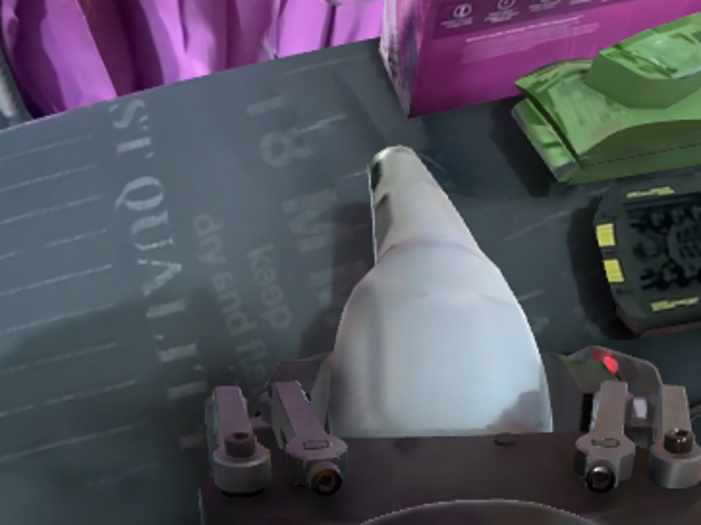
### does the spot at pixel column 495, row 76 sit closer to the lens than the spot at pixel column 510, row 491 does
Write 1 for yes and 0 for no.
0

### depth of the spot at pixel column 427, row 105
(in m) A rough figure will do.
around 0.38 meters

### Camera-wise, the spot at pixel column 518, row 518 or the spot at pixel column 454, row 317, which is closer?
the spot at pixel column 518, row 518

